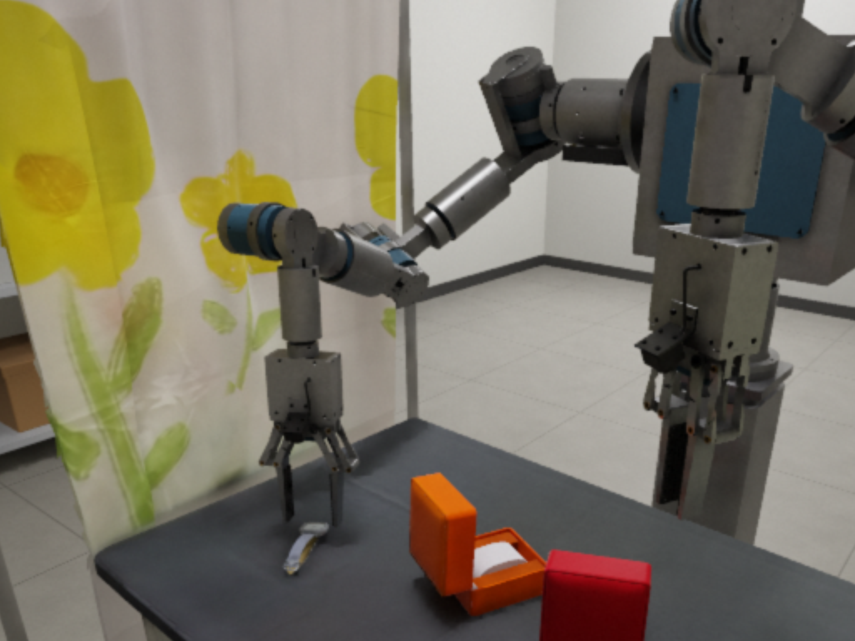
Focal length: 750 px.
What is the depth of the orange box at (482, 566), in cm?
88.4
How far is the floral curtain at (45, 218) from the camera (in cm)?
77.9
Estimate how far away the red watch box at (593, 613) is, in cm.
70.0
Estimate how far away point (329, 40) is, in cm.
103.5
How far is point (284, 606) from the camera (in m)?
0.868
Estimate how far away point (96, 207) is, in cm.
83.9
